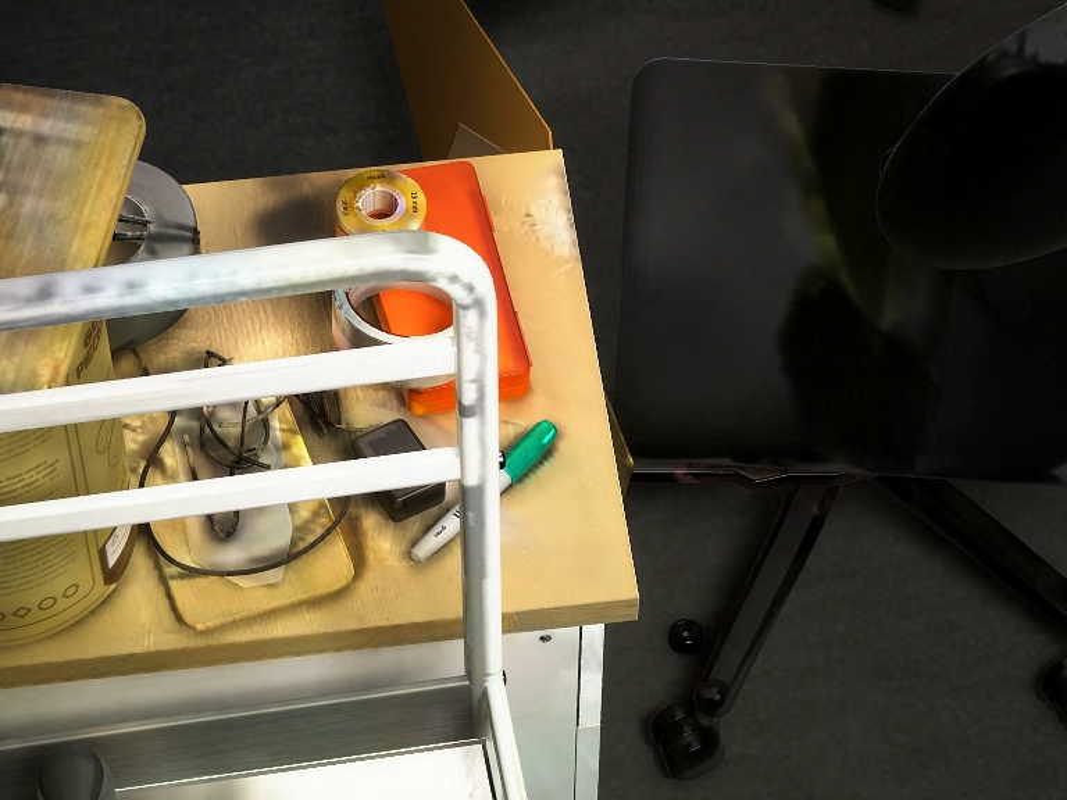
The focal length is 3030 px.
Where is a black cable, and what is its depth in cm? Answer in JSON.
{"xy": [211, 429], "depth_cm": 202.3}
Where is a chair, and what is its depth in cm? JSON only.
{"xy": [817, 321], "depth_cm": 270.6}
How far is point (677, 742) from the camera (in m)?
2.917
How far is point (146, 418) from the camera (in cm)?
204.7
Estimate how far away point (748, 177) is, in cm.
281.0
